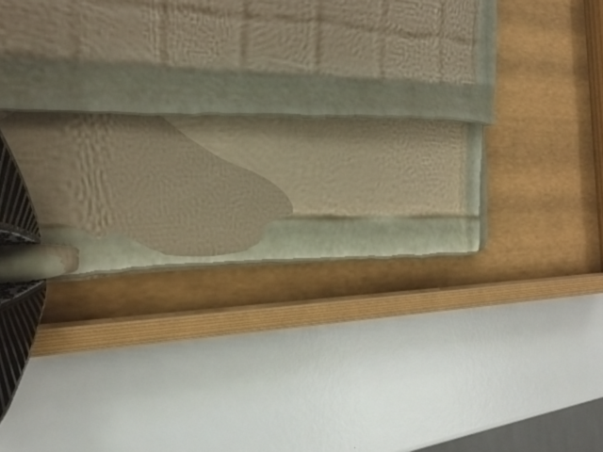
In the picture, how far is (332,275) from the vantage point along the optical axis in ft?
0.878

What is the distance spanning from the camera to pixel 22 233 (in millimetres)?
175

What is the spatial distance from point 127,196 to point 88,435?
0.274 ft

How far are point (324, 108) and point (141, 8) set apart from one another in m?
0.071

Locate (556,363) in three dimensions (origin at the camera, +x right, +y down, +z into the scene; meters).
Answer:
(0.127, 0.068, 0.334)

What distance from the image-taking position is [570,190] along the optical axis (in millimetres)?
334

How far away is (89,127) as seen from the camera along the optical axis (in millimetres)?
214

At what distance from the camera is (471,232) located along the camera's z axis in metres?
0.284

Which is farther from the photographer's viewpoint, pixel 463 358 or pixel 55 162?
pixel 463 358

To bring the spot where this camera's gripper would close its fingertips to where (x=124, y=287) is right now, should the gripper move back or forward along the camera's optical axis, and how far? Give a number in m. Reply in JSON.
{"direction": "forward", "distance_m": 0.032}

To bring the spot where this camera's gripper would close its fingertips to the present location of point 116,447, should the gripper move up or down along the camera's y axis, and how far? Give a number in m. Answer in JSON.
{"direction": "down", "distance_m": 0.066}

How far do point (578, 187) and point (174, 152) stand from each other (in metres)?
0.212

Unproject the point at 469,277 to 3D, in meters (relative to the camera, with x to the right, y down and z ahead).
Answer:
(0.075, 0.023, 0.301)

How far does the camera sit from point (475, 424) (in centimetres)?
30.8

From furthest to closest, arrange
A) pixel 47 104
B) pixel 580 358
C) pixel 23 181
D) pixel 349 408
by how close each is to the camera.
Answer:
pixel 580 358, pixel 349 408, pixel 47 104, pixel 23 181

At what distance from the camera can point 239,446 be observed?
0.254 metres

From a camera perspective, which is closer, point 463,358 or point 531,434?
point 463,358

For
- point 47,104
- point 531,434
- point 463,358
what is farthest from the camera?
point 531,434

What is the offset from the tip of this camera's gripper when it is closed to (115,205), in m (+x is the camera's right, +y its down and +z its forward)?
(0.022, -0.017, 0.018)

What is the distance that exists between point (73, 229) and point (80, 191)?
12mm

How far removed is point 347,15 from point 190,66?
2.57 inches

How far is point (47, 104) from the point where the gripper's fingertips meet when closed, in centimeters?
4.8

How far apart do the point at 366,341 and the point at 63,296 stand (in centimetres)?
12.6

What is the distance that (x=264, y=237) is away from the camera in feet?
0.789

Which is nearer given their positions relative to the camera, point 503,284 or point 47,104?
point 47,104

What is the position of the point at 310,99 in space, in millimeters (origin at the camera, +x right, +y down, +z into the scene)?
(3, -46, 242)

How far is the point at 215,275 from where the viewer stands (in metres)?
0.245
